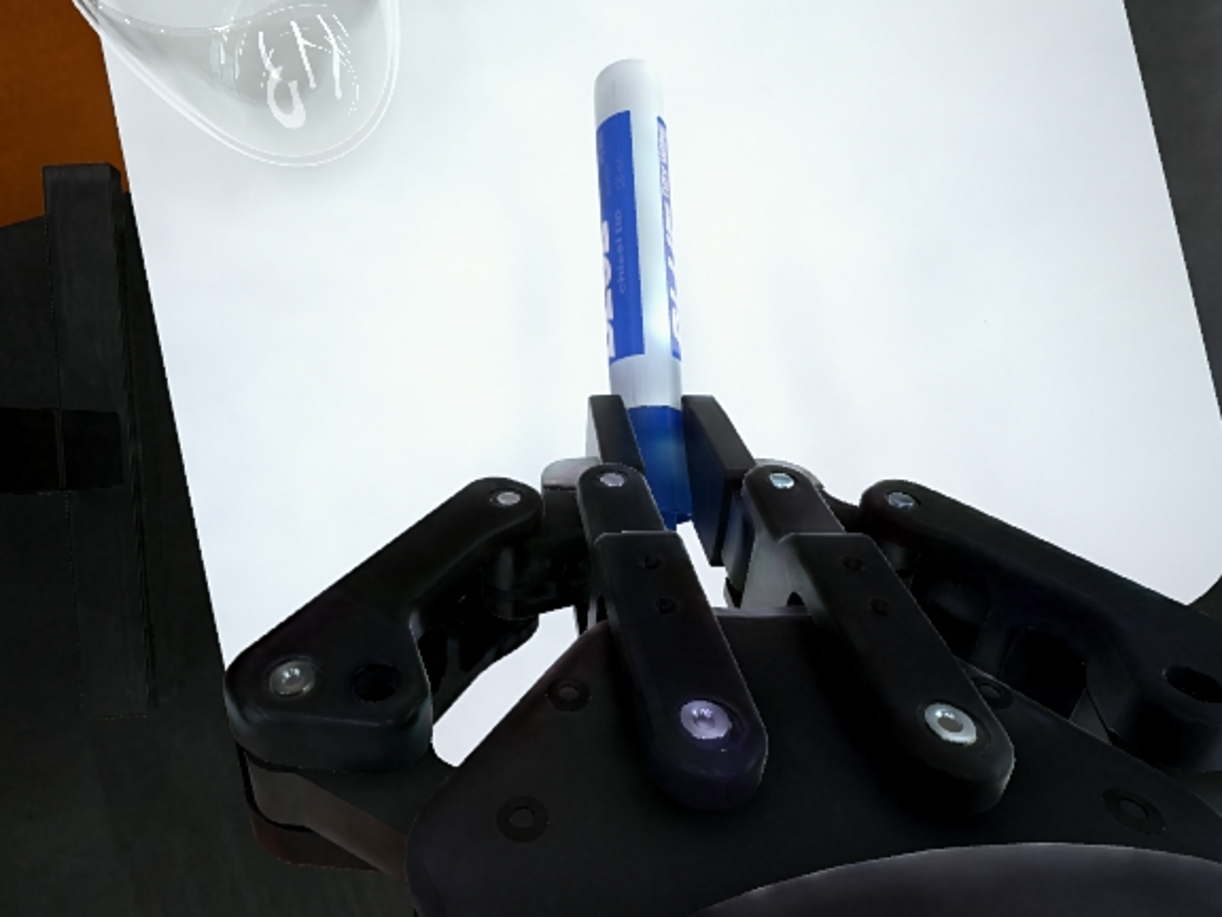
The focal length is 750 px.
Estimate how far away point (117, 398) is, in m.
0.822
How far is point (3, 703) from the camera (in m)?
0.915
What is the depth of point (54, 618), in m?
0.915
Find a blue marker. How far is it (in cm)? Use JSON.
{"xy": [626, 111], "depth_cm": 18.3}
